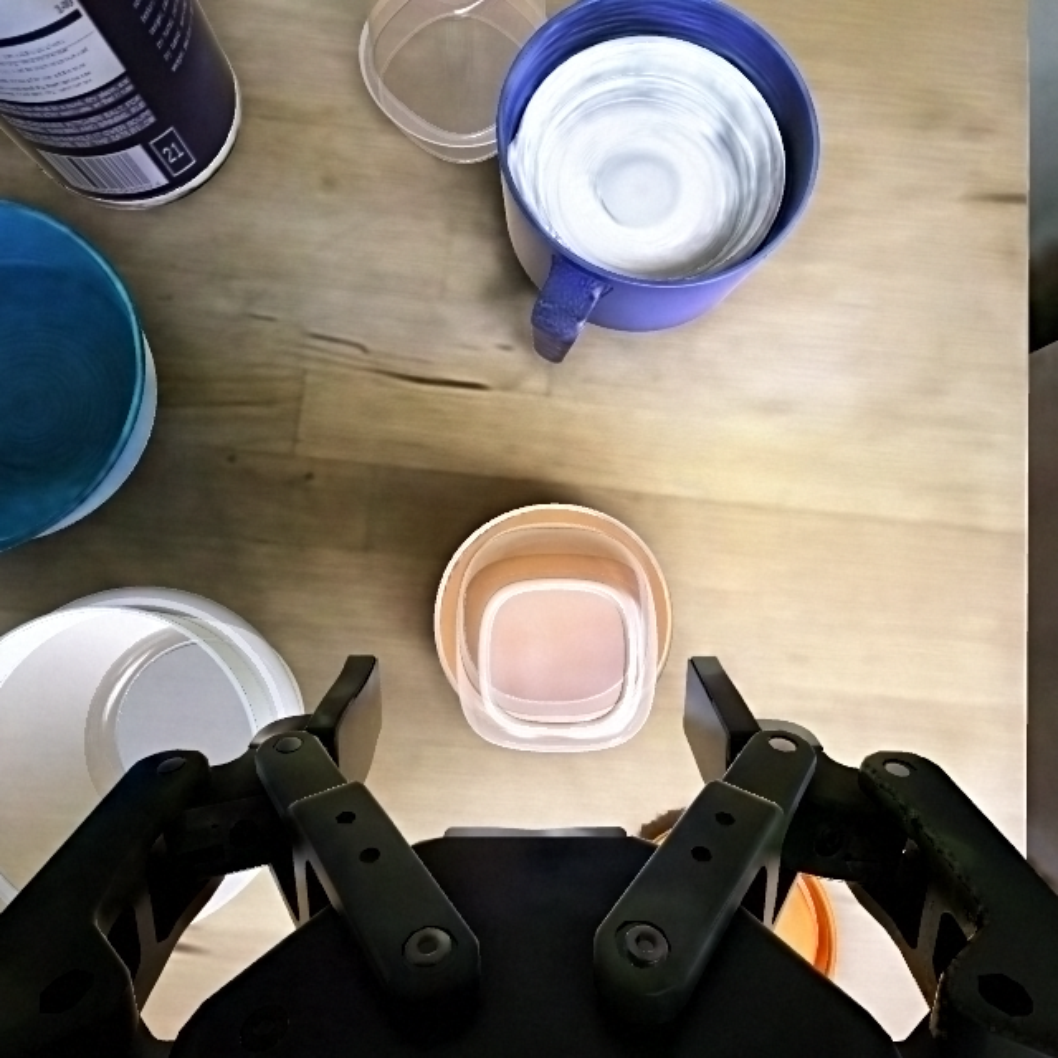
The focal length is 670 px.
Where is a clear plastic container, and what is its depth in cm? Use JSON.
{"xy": [519, 602], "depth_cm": 16.2}
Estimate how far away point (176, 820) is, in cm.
11.6
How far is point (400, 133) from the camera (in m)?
0.266
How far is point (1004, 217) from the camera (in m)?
0.275
